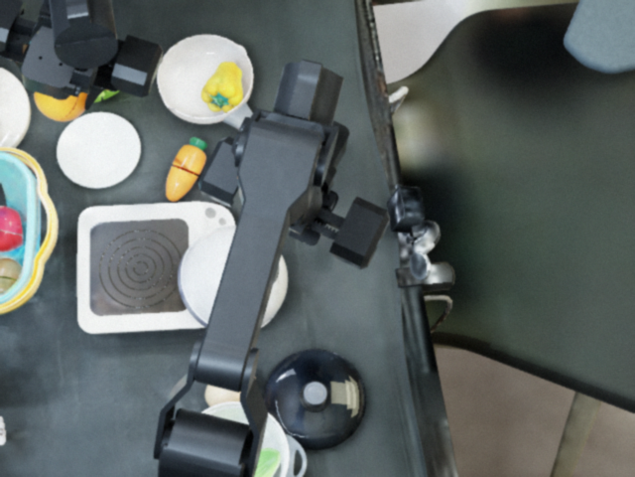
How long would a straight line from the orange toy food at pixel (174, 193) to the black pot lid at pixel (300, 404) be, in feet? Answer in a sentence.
distance from the orange toy food at pixel (174, 193) to the black pot lid at pixel (300, 404) is roughly 1.0 ft
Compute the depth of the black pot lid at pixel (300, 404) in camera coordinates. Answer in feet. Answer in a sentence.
From where the picture was taken, the black pot lid at pixel (300, 404) is about 4.3 ft away.
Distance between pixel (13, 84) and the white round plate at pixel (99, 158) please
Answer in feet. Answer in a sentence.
The direct distance between pixel (13, 84) and the white round plate at pixel (99, 158) works out to 0.5 ft.
